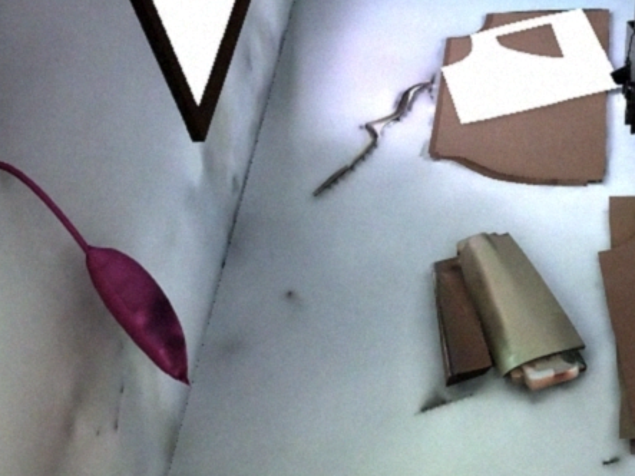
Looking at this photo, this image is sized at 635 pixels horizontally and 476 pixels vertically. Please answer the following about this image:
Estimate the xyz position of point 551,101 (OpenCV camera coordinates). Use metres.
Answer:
(0.527, -0.309, 2.169)

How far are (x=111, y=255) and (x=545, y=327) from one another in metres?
0.80

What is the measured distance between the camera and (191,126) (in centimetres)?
189.7

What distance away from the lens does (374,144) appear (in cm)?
220.8

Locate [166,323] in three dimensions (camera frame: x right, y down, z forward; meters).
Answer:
(-0.228, 0.129, 1.494)

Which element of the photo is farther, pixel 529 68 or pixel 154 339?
pixel 529 68

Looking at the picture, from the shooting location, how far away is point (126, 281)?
1419 millimetres

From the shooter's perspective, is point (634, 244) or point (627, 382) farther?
point (634, 244)

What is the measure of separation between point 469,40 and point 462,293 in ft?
2.54

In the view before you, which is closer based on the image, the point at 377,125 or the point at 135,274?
the point at 135,274

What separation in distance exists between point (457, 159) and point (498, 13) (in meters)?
0.50

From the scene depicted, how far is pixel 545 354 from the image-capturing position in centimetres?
171.5

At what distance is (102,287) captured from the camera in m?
1.41

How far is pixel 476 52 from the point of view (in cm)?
232.4

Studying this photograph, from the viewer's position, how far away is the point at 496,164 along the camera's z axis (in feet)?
6.85

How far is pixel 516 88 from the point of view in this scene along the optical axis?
2.22 meters

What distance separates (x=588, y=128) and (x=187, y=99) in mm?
874

